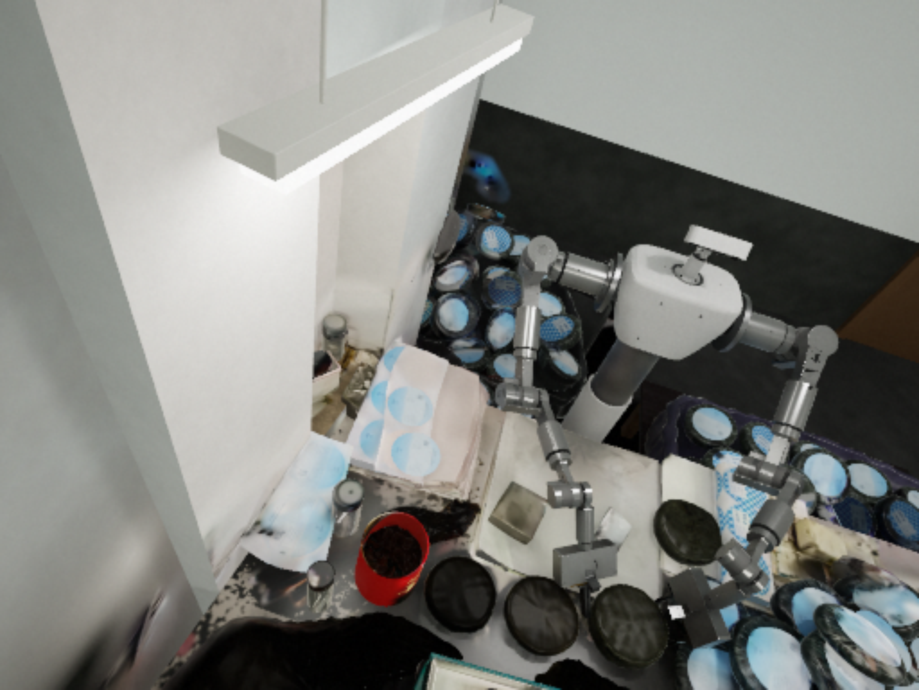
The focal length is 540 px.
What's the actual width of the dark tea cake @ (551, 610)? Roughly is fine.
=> about 0.2 metres
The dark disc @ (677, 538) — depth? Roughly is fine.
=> about 1.6 metres
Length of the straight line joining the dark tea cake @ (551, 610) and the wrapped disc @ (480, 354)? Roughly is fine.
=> about 1.1 metres
